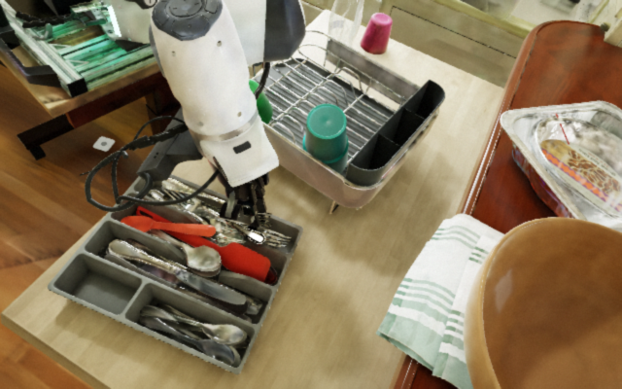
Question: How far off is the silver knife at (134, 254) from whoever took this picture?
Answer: 66.1 cm.

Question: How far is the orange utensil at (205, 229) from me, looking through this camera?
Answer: 69.1 cm.

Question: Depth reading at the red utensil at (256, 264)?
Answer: 66.5 cm.

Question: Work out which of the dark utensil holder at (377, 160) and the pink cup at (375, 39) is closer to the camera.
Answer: The dark utensil holder.

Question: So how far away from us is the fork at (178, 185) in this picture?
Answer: 70.2 cm.

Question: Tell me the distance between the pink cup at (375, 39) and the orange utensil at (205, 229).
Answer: 69.9 cm.

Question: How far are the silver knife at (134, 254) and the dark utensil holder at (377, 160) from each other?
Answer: 45.2 cm.

